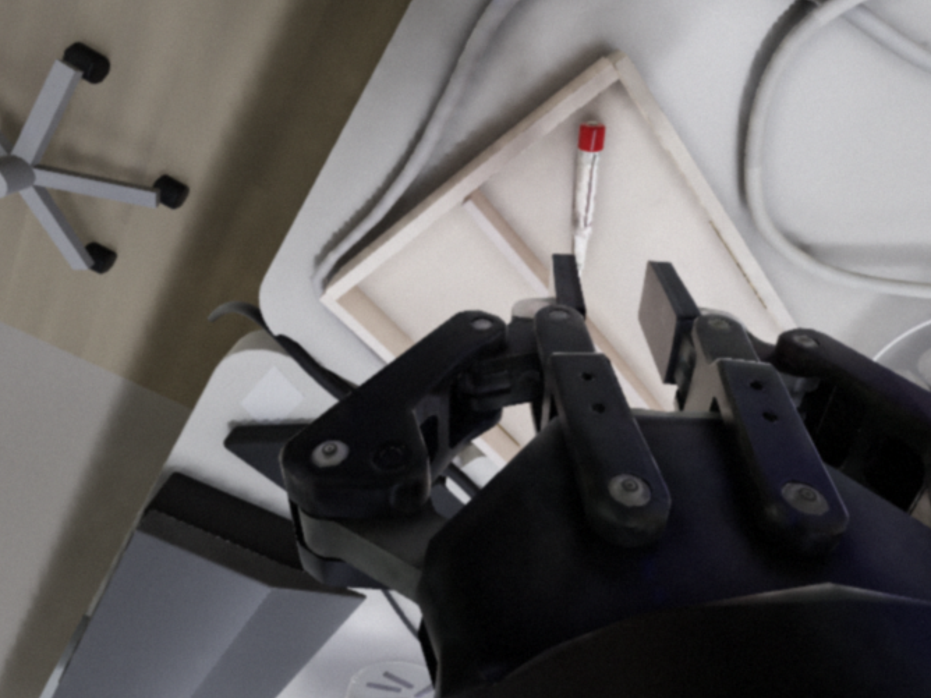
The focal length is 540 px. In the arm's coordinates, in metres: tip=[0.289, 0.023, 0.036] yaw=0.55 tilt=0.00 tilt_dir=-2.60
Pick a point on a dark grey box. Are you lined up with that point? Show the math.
Dark grey box: pixel (159, 672)
Going straight down, the gripper lands at: (581, 196)
Gap right in the image ≈ -0.269 m
Gap up in the image ≈ -0.352 m
Image right, in the arm's axes = (cos(yaw), sin(yaw)) = (cos(0.55), sin(0.55)) = (0.853, 0.523)
Image up, in the arm's axes = (-sin(yaw), cos(yaw)) = (-0.523, 0.853)
Move = gap right × image right + gap up × image up = -0.269 × (0.853, 0.523) + (-0.352) × (-0.523, 0.853) = (-0.045, -0.441) m
Target = tip + move = (0.289, 0.023) + (-0.045, -0.441) = (0.244, -0.418) m
Length of the move = √((-0.045)² + (-0.441)²) = 0.443 m
Lined up (within 0.02 m)? 0.443 ≥ 0.02, so no
